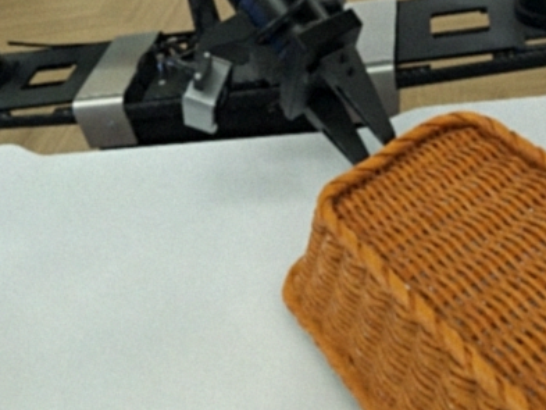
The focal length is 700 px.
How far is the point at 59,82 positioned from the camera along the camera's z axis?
0.832m

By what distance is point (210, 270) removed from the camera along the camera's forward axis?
52.5cm

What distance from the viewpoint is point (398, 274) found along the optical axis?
1.221ft

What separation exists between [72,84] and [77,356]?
39.4 centimetres

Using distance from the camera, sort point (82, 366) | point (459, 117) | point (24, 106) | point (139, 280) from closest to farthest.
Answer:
point (459, 117) < point (82, 366) < point (139, 280) < point (24, 106)

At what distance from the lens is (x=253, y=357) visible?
1.501 ft

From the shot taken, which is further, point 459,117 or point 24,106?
point 24,106

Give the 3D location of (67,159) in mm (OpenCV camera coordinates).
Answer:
(-199, -45, 682)

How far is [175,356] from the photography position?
1.553ft

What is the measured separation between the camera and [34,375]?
1.609ft

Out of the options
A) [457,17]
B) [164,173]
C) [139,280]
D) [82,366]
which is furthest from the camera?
[457,17]

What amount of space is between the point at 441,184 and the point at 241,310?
0.166 metres

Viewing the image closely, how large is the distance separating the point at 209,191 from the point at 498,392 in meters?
0.342

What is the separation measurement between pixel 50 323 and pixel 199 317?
4.58 inches

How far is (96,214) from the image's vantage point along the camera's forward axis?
60.7 cm

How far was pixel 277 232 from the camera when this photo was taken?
1.763ft

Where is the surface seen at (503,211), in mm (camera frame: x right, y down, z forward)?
(127, 4, 383)

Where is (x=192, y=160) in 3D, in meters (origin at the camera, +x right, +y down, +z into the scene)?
(-0.073, -0.041, 0.632)

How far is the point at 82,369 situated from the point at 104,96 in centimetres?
34.4

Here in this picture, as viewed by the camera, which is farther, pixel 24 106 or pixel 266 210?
pixel 24 106

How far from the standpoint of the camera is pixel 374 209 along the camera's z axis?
0.407m

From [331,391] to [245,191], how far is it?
208mm
